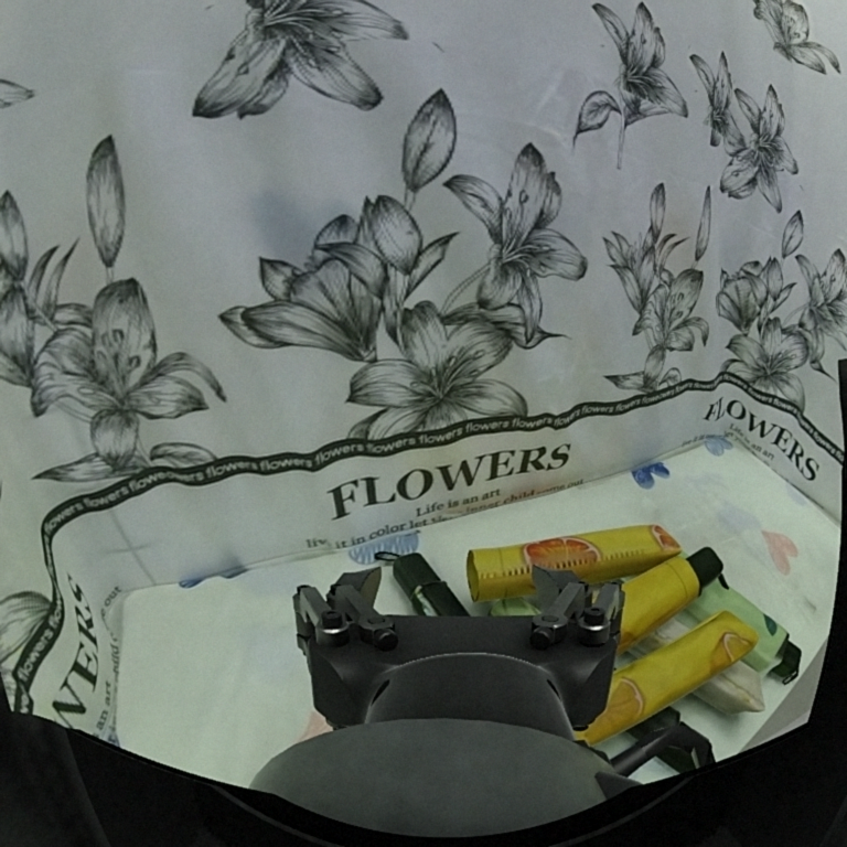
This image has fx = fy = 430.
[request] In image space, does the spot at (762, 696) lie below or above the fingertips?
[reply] The spot at (762, 696) appears below the fingertips in the photo.
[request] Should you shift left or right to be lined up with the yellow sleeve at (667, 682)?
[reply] The answer is right.
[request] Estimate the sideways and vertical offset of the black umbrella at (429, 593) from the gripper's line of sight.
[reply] 0.9 in to the left and 2.9 in down, then it's aligned.
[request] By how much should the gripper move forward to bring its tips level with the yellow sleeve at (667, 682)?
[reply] 1.1 in.
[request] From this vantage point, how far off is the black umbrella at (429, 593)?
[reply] 15.1 in from the camera.
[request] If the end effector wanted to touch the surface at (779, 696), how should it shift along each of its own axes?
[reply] It needs 13.8 in to the right, 8.0 in down and 2.9 in forward.
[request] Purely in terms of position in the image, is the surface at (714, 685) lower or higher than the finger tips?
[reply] In the image, the surface at (714, 685) appears lower than the finger tips.
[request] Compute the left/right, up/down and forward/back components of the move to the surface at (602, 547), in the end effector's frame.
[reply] The TCP reaches the surface at (602, 547) after a tool-frame translation of 5.4 in to the right, 1.1 in down and 5.4 in forward.
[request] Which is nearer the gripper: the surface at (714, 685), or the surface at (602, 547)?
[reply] It's the surface at (602, 547).
